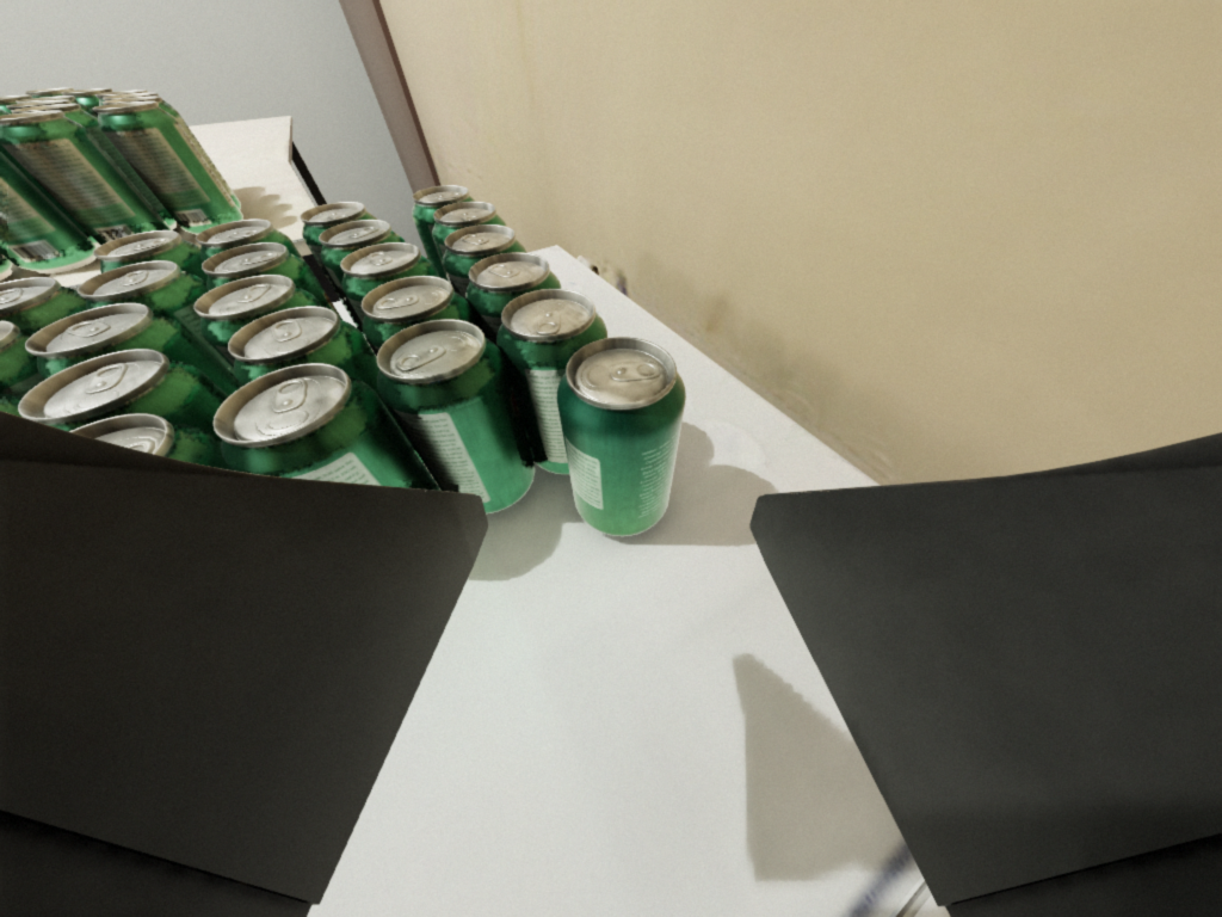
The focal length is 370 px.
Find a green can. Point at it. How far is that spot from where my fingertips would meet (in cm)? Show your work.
Where the fingertips would meet: at (619, 511), depth ≈ 10.2 cm
Green can: at (625, 393), depth ≈ 17.2 cm
Forward = object depth - fingertip depth = 17.2 - 10.2 = 7.0 cm
Right of the fingertips ≈ 0.5 cm
Down from the fingertips ≈ -4.5 cm
Total distance = √(forward² + right² + down²) = √(7.0² + 0.5² + (-4.5)²) = 8.3 cm
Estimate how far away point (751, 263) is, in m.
0.366
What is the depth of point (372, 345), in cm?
22.4
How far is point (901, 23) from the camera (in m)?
0.210
